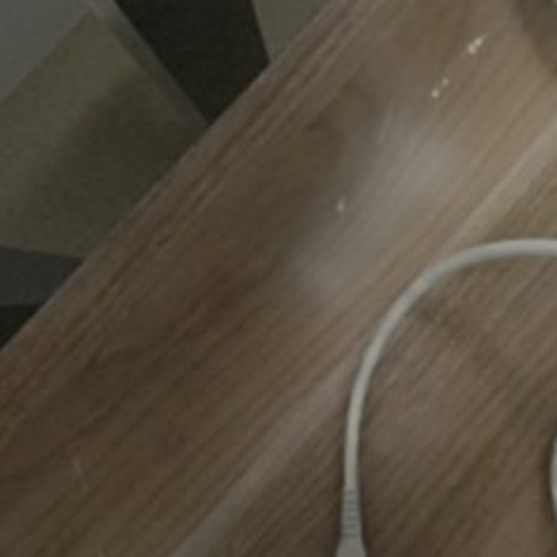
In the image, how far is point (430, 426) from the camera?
17.5cm

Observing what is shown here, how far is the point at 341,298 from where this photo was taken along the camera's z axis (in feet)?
0.60

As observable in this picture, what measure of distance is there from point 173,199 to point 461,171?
0.12 metres

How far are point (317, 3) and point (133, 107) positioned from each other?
1.731 ft

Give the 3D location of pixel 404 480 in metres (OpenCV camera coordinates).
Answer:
(0.052, 0.080, 0.176)

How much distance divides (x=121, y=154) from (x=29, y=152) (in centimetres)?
22.6

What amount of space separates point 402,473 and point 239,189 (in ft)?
0.44

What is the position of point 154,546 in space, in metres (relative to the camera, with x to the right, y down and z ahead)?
(-0.046, 0.104, 0.190)

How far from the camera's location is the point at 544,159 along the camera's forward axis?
0.17 meters

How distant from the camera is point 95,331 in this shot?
0.20m

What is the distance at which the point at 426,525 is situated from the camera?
0.17m

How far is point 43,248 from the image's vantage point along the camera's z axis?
1150 millimetres

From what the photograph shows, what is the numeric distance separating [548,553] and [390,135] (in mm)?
180

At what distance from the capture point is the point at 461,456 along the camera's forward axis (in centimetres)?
17.3

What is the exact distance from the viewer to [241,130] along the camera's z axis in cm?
19.1

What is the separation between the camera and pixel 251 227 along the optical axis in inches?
7.43

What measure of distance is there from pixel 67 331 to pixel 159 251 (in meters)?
0.05

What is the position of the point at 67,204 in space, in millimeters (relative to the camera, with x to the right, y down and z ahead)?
(-494, -189, 1146)
